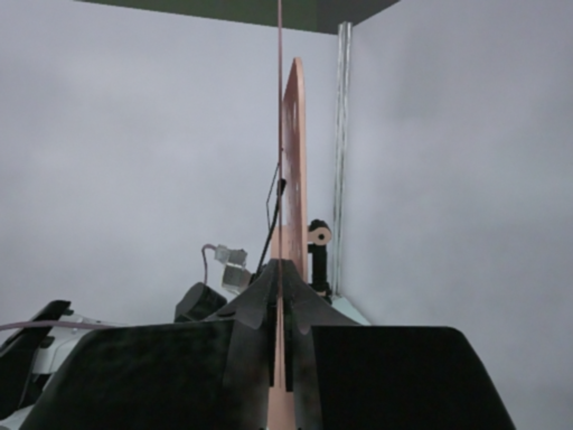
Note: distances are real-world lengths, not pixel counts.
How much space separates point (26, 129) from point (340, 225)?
0.87m

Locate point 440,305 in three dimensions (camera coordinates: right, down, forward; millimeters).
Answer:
(388, 227, 584)

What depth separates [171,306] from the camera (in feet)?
2.39

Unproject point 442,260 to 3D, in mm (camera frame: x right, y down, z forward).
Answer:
(374, 109, 555)

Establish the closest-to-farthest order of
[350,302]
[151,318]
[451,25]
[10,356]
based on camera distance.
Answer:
[10,356], [451,25], [151,318], [350,302]

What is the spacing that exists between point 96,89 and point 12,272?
46.7cm

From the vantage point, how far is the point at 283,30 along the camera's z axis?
627 mm

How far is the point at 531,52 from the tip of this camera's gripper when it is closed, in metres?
0.52

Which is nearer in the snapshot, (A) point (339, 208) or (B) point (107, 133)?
(B) point (107, 133)

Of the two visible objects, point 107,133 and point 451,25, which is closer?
point 451,25

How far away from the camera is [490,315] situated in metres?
0.48

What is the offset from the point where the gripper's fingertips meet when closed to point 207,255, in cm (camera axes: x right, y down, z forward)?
(-24.4, 10.3, 58.9)

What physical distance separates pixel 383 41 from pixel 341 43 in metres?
0.13

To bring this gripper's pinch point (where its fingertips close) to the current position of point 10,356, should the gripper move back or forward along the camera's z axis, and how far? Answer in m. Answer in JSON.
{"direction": "forward", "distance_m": 0.137}

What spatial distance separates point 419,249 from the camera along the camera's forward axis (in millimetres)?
608

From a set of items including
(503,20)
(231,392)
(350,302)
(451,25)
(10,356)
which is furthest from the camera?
(350,302)

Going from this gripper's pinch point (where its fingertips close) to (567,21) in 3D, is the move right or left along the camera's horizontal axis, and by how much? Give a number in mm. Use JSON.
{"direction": "right", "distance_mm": 392}

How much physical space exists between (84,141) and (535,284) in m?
0.94

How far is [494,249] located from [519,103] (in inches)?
10.28

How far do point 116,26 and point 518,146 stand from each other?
0.81 metres

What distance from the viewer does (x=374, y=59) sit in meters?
0.62

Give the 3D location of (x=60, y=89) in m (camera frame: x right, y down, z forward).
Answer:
(-0.469, -0.262, 0.482)

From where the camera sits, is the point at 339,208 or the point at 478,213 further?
the point at 339,208

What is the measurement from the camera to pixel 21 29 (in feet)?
1.43

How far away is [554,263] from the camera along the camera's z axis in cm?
37.9

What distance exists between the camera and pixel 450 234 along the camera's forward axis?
20.69 inches

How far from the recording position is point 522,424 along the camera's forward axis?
473 mm
